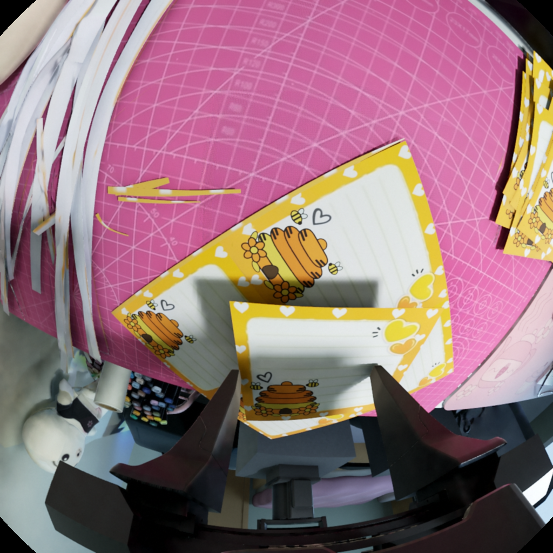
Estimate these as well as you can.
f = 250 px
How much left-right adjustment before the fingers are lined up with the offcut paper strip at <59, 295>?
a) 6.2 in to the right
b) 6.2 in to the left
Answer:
b
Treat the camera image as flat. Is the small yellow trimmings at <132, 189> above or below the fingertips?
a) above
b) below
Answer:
a
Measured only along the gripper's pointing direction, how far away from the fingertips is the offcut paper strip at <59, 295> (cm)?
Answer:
1.7 cm
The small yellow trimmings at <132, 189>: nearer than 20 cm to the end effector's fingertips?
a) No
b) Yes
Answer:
b
